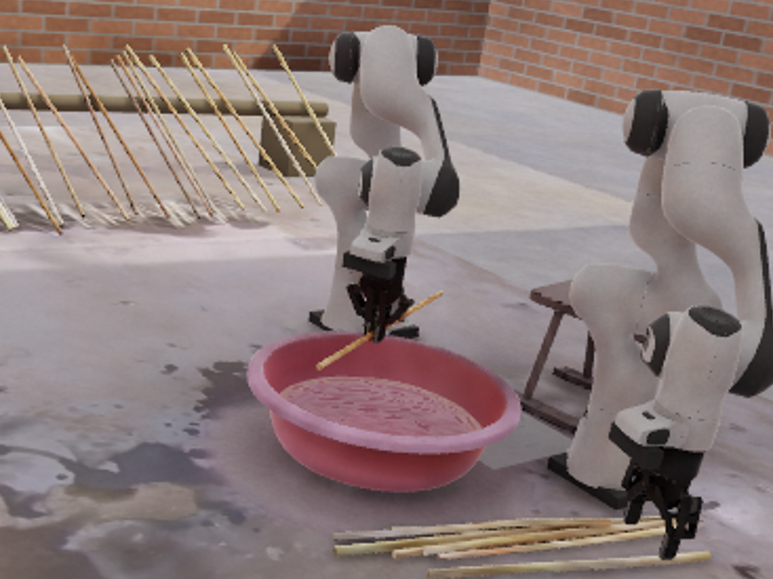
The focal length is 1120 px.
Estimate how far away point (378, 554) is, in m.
1.741
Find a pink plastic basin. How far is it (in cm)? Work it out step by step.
Location: (354, 401)
Endpoints: (257, 398), (515, 427)
Size in the image = sqrt((515 - 257)^2 + (427 - 398)^2) = 260 px
Real size ≈ 44.4 cm
Distance from the camera = focal length * real size / size in the image = 1120 * 44.4 / 260 = 191.3 cm
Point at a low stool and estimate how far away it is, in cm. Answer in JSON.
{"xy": [561, 289], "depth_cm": 239.1}
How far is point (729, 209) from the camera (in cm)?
157.3
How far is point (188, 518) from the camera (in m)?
1.773
